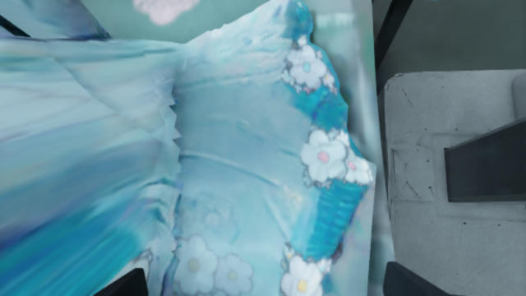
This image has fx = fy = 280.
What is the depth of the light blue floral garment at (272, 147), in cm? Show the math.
Actual span ~ 8.1 cm
Endpoints: (179, 147), (356, 147)
Apparent span = 356 - 179 = 177 px
Distance from the camera = focal length * actual span / apparent span = 280 * 8.1 / 177 = 12.8 cm
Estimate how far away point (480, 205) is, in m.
0.610
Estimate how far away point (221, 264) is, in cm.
12.0
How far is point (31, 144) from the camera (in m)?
0.068
